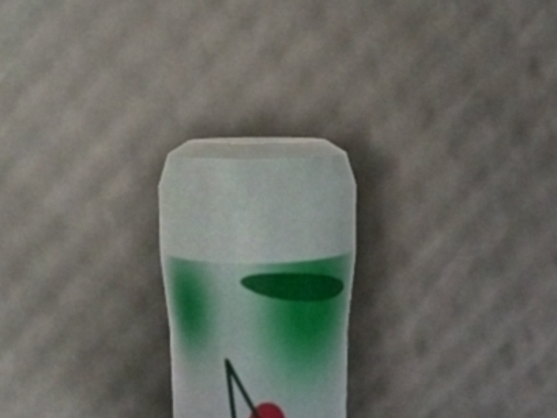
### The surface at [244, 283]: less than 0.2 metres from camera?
Yes

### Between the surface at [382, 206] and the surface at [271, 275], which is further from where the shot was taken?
The surface at [382, 206]

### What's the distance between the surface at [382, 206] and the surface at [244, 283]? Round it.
Around 0.05 metres

